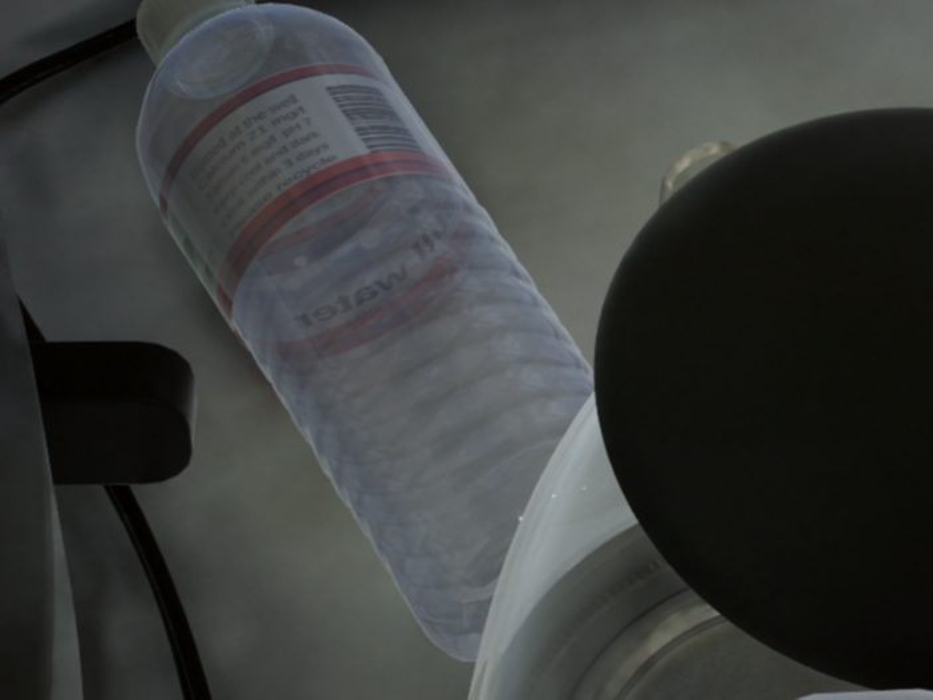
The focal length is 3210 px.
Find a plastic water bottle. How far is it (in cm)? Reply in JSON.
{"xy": [372, 237], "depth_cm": 70.6}
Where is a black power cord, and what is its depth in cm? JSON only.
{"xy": [130, 516], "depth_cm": 70.3}
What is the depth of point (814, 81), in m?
0.823
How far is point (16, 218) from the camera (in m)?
0.781
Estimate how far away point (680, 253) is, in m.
0.528
